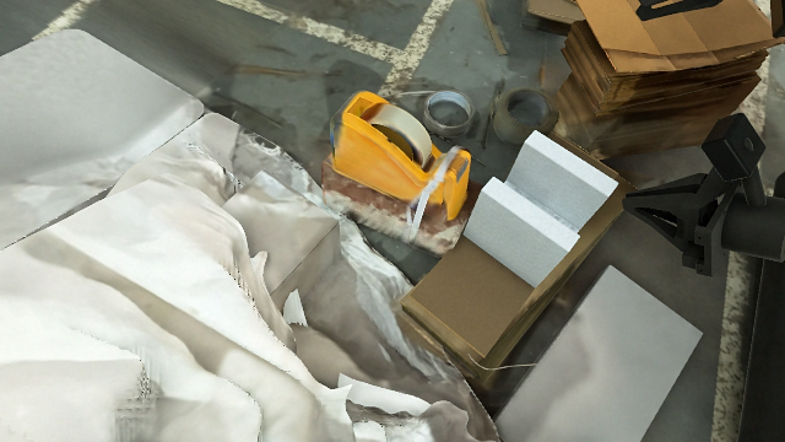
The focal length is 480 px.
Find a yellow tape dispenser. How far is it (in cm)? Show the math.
Position in the image: (388, 176)
Endpoints: (331, 118), (465, 188)
Span in pixels = sqrt((465 - 331)^2 + (188 - 118)^2) = 151 px
Real span ≈ 20.4 cm
Distance = focal length * real span / span in pixels = 480 * 20.4 / 151 = 64.8 cm
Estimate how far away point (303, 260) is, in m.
0.575
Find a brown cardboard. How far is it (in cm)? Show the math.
Position in the image: (466, 294)
Endpoints: (436, 265), (510, 323)
Span in pixels = sqrt((510 - 436)^2 + (323 - 265)^2) = 94 px
Real span ≈ 12.6 cm
Distance = focal length * real span / span in pixels = 480 * 12.6 / 94 = 64.3 cm
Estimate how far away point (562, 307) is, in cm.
69.3
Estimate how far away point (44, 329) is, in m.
0.389
